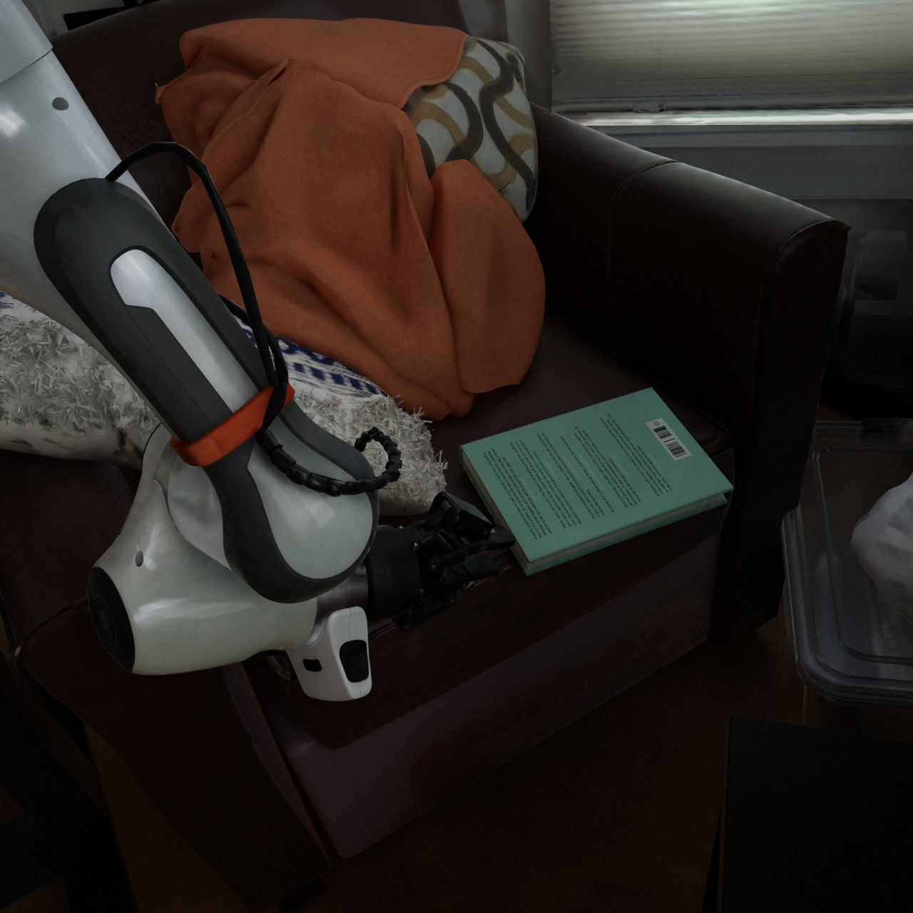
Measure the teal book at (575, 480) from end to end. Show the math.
True span ~ 23.8 cm
Opposite edges: (489, 512), (693, 437)
Span in the image = sqrt((693 - 489)**2 + (512 - 437)**2) = 217 px
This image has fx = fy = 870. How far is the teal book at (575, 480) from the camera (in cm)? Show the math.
Distance = focal length * true span / span in the image = 870 * 23.8 / 217 = 95.4 cm
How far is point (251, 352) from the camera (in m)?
0.46
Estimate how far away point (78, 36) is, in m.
1.10
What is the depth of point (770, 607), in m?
1.23
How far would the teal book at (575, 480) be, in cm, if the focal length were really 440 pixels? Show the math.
Distance = focal length * true span / span in the image = 440 * 23.8 / 217 = 48.3 cm
